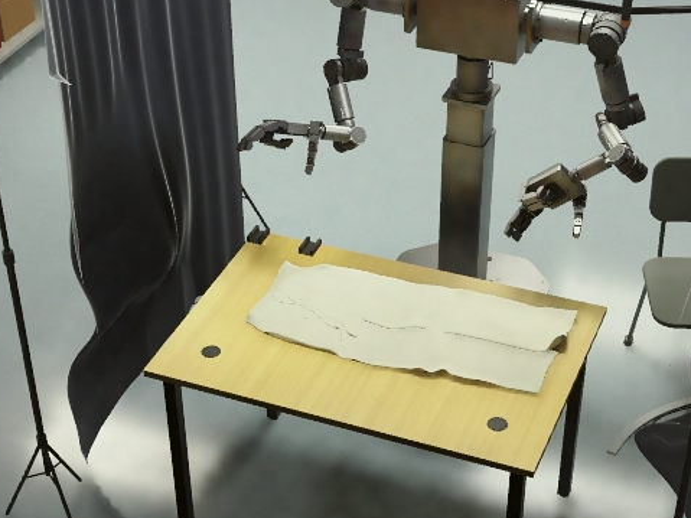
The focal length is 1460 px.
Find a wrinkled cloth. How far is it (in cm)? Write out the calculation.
Location: (476, 347)
Edges: (262, 298), (558, 353)
Span in the image = √((558 - 262)² + (353 - 298)²) = 301 px
Real span ≈ 92.0 cm
Distance from the camera = focal length · real span / span in the image = 1460 · 92.0 / 301 = 446.2 cm
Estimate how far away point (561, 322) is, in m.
4.414
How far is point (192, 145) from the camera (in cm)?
535.6
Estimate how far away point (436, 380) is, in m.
4.222
